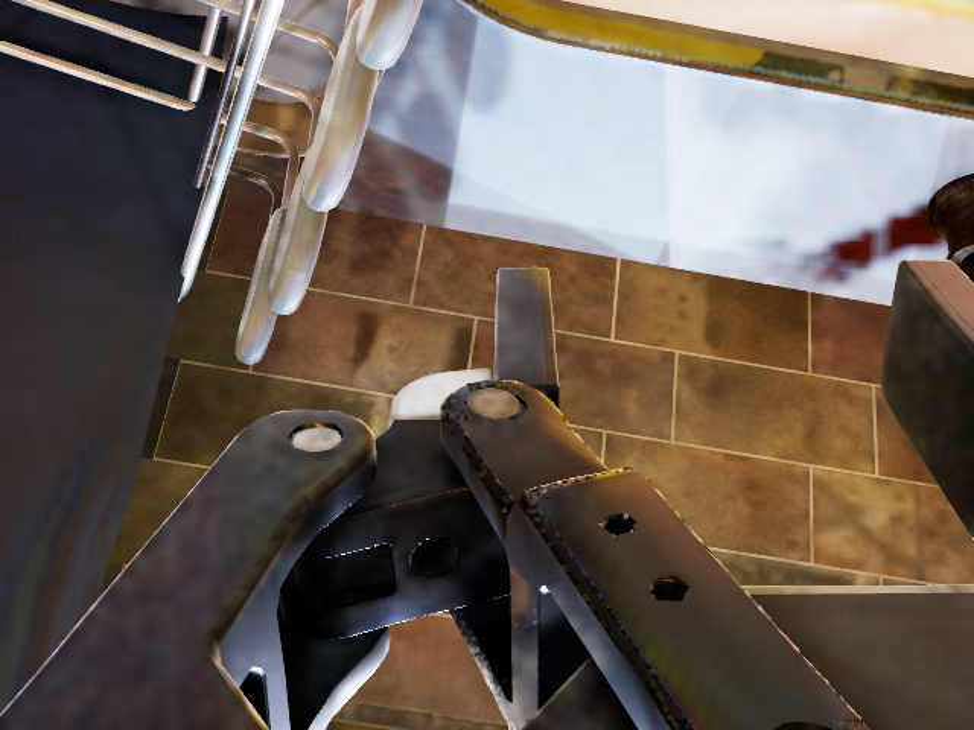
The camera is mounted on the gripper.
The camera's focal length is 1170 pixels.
* **distance from fingertips to the dish rack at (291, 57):** 13.3in
* **forward TCP travel left to the surface at (17, 390):** 8.0in
* **pre-approach TCP alignment for the surface at (76, 534):** 6.7in to the left, 6.3in down
* **fingertip approach distance the surface at (76, 534):** 6.8in
* **the surface at (553, 184) forward separation from fingertips along the approach axis:** 14.1in
* **gripper-frame vertical shift to the surface at (17, 390):** 4.7in down
